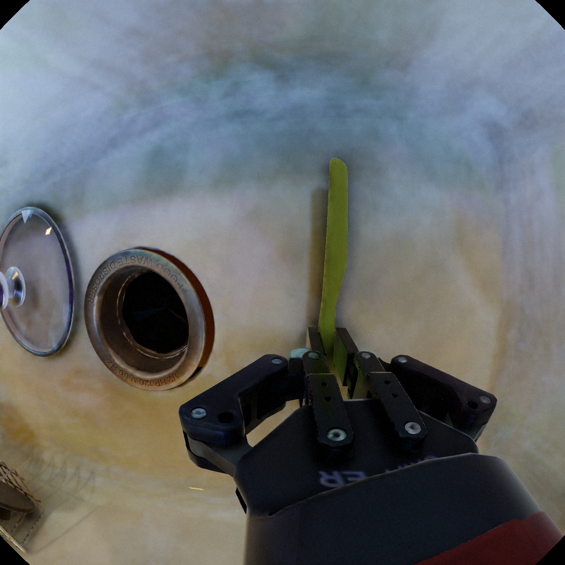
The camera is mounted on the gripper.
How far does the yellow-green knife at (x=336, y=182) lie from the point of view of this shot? Around 14.1 centimeters.
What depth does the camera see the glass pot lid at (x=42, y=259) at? Depth: 15.4 centimeters.
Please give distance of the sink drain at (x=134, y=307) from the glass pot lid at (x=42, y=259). Somewhere around 10.3 centimeters.
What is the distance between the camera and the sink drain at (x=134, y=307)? Depth: 22.6 centimeters.
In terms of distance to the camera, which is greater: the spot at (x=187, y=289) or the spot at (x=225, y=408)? The spot at (x=187, y=289) is the more distant one.
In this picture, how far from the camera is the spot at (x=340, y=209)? About 14.5 centimeters.
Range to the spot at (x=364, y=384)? The camera is 10.4 centimeters from the spot at (x=364, y=384).
